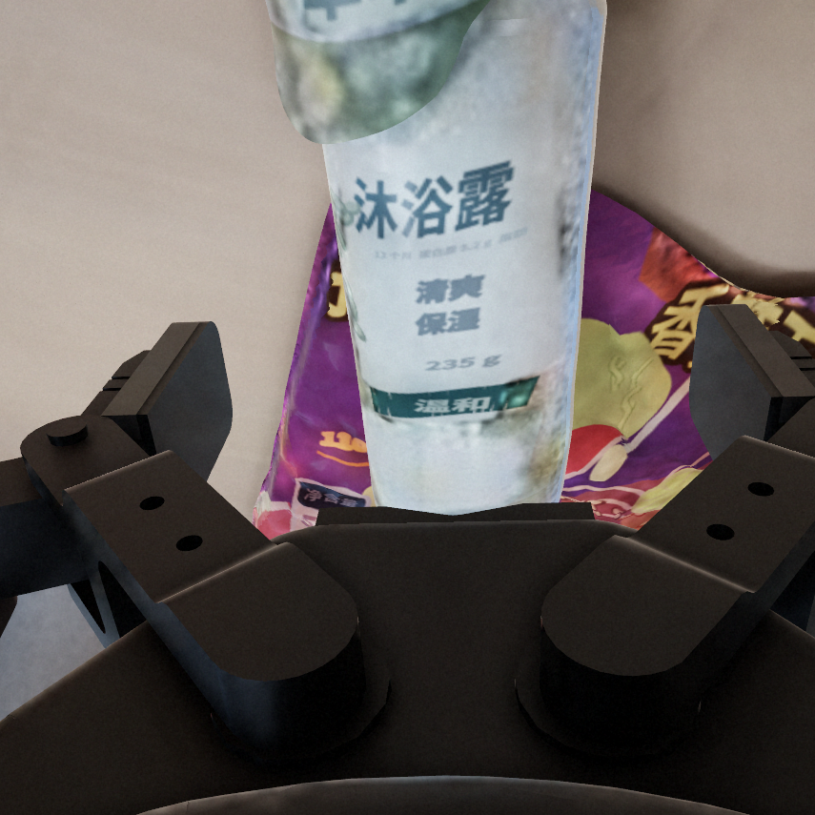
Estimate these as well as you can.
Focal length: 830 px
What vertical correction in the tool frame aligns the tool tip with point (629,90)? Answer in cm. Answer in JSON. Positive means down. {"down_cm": -3.0}
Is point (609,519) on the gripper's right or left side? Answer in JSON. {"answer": "right"}
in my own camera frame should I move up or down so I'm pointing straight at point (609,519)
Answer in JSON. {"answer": "down"}
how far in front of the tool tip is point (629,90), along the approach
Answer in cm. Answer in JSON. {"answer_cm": 11.5}
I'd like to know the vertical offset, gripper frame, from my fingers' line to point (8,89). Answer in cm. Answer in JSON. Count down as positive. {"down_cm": -3.0}
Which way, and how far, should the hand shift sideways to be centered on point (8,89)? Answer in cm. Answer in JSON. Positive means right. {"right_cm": -13.0}
